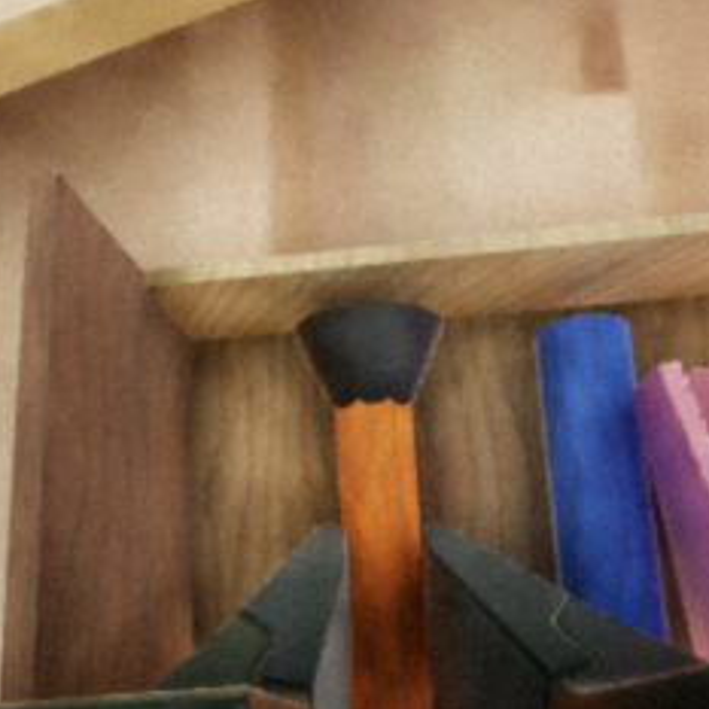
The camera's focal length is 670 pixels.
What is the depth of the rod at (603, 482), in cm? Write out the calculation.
Real span ~ 1.5 cm
Edges: (548, 490), (647, 476)
Apparent span = sqrt((647 - 548)**2 + (490 - 476)**2) = 100 px
Distance = focal length * real span / apparent span = 670 * 1.5 / 100 = 10.1 cm
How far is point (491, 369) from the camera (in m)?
0.120
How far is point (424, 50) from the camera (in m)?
0.144
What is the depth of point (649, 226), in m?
0.098
